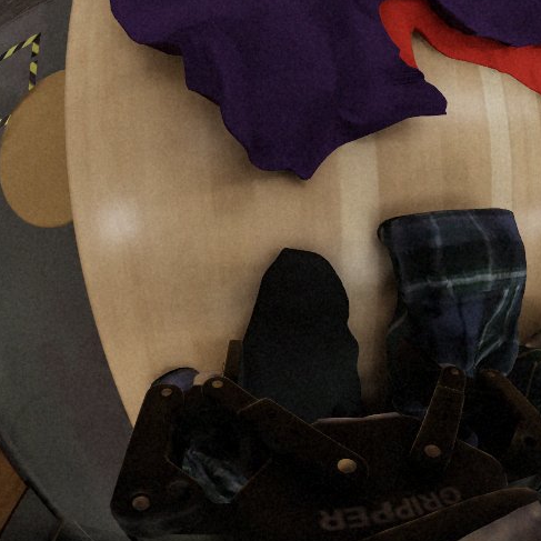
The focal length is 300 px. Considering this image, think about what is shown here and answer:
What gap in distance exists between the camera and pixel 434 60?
15.5 cm

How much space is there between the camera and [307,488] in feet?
0.192

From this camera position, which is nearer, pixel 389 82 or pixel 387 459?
pixel 387 459

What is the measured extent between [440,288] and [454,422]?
10.1 centimetres

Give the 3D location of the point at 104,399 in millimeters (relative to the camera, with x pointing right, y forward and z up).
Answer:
(-904, 1323, -686)

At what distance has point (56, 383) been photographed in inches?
50.75

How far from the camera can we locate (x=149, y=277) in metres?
0.182

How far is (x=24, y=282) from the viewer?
3.776ft

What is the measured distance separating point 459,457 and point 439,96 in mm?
181

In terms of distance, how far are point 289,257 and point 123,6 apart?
7.16 inches

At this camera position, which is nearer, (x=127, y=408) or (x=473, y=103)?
(x=473, y=103)

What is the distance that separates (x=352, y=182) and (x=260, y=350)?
4.64 inches

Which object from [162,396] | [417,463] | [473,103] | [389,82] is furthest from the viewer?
[473,103]

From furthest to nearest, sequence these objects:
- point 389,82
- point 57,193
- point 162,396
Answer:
1. point 57,193
2. point 389,82
3. point 162,396

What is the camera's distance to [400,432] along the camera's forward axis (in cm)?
7.7

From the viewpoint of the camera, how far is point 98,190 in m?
0.165

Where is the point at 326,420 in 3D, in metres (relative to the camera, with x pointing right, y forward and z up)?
(0.018, 0.086, -0.048)

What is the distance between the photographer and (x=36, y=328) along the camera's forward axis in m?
1.209

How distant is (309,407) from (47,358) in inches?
66.88

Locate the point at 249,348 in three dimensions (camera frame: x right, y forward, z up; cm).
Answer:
(-1.3, 17.3, -4.7)

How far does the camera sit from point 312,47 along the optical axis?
113mm

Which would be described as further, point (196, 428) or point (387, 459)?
point (196, 428)

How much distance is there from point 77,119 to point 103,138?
0.028m
